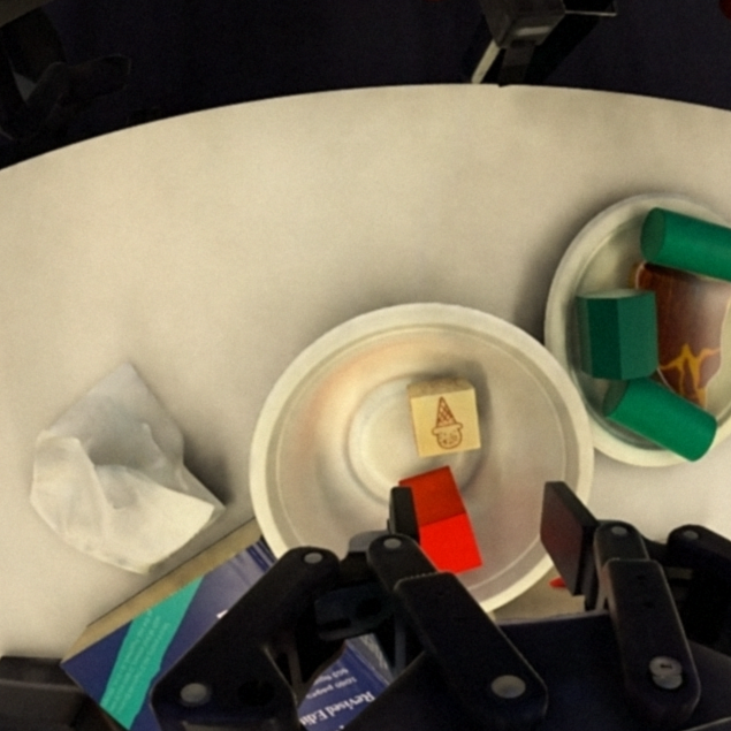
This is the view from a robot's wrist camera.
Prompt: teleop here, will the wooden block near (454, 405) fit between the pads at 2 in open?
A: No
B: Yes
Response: B: Yes

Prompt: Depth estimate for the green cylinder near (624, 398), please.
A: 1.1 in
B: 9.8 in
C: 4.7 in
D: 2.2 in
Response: B: 9.8 in

